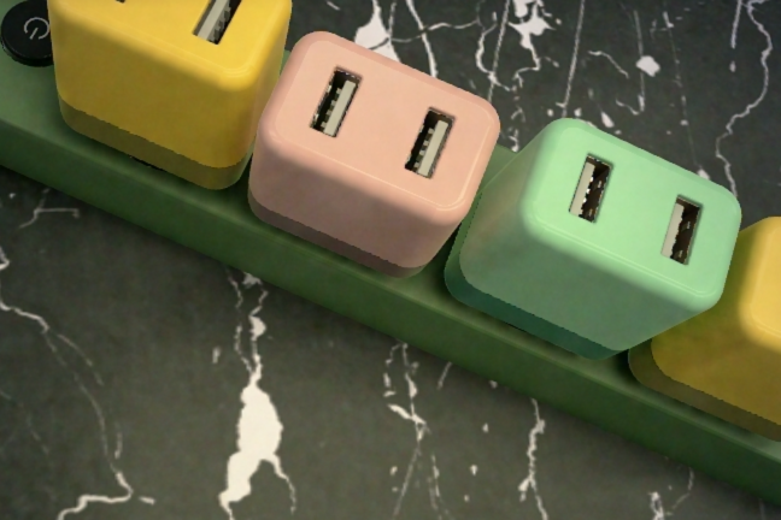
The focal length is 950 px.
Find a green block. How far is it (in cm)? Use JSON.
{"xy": [552, 267], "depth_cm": 17.1}
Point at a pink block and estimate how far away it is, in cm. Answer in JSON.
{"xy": [374, 188], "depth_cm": 16.3}
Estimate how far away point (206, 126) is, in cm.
17.8
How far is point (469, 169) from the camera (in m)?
0.17
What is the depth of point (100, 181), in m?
0.22
